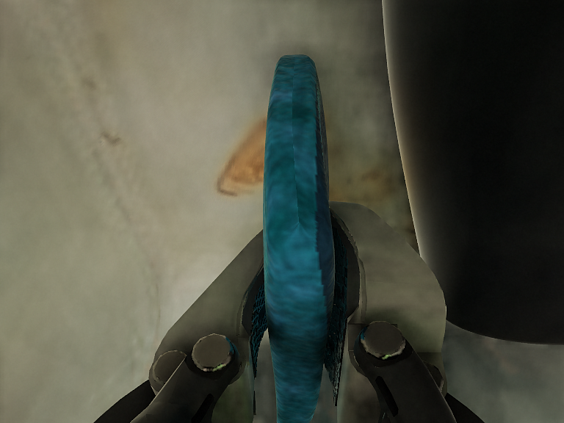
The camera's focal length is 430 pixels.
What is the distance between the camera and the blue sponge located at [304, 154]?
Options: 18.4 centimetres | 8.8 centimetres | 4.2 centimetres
8.8 centimetres
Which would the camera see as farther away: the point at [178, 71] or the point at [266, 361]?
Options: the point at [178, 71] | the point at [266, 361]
the point at [266, 361]
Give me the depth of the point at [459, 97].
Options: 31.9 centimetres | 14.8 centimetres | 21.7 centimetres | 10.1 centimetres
10.1 centimetres
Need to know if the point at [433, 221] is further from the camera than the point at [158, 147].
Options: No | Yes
No
